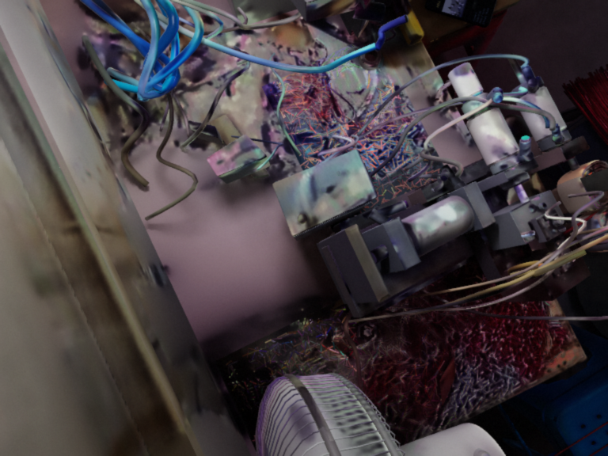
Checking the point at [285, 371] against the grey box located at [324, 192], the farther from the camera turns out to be the point at [285, 371].
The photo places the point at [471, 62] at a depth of 46.8 inches.
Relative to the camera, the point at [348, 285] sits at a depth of 18.2 inches.
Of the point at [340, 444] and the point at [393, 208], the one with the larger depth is the point at [393, 208].
